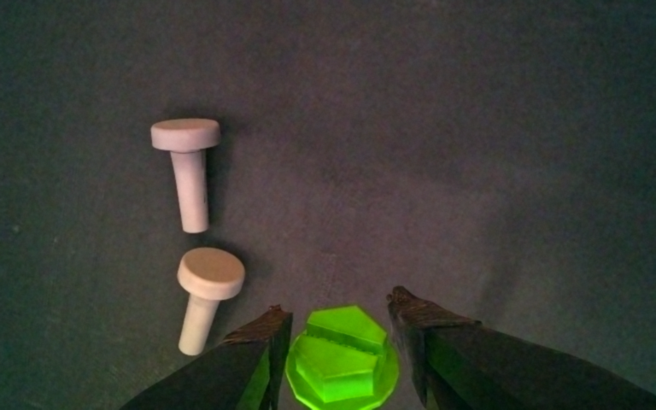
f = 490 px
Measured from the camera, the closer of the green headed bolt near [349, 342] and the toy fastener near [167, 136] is the green headed bolt.
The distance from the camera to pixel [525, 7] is 0.22m.
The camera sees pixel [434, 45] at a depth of 0.23m.
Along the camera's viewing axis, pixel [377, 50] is 0.24m out.
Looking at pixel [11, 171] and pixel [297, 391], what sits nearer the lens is pixel [297, 391].
